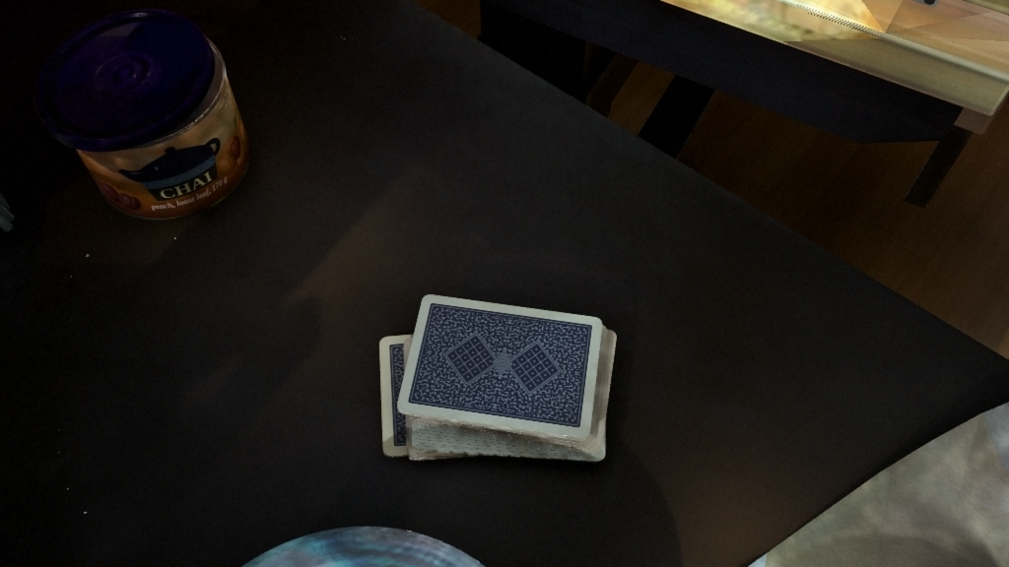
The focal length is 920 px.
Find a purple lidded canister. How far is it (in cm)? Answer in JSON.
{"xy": [102, 81], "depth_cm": 46.0}
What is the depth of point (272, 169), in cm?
51.7
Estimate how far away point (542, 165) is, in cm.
51.9
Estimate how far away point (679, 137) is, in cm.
134.2
